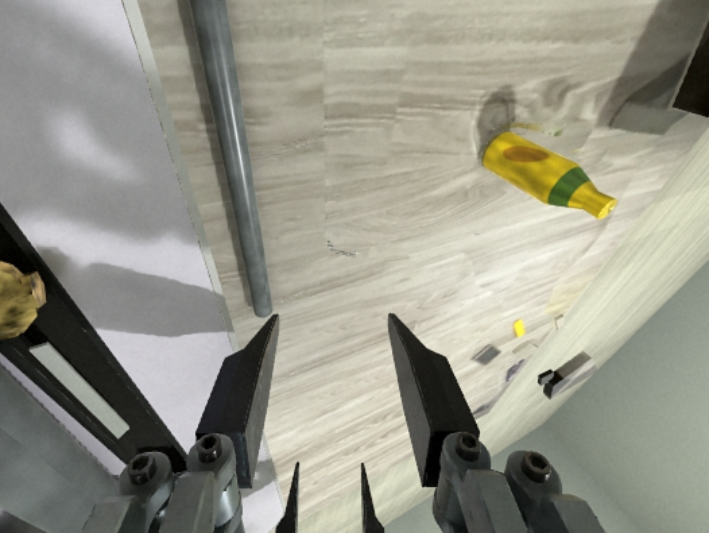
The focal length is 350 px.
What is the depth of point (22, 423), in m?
0.092
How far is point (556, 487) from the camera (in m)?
0.070
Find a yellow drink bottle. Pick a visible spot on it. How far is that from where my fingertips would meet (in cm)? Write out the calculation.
Where the fingertips would meet: at (333, 319), depth ≈ 14.3 cm
Yellow drink bottle: at (530, 172), depth ≈ 45.0 cm
Forward = object depth − fingertip depth = 45.0 − 14.3 = 30.7 cm
Right of the fingertips ≈ 25.9 cm
Down from the fingertips ≈ -11.6 cm
Total distance = √(forward² + right² + down²) = √(30.7² + 25.9² + (-11.6)²) = 41.8 cm
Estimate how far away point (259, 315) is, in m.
0.471
